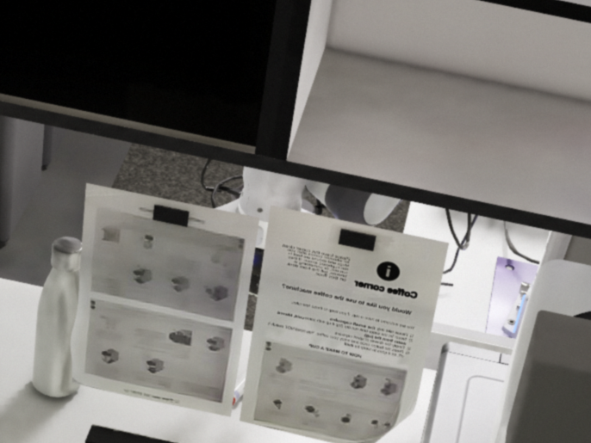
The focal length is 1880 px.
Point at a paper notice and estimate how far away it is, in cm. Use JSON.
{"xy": [324, 335], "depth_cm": 217.0}
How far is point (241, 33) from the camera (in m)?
1.973
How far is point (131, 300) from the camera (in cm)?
218.7
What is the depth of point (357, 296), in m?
2.130
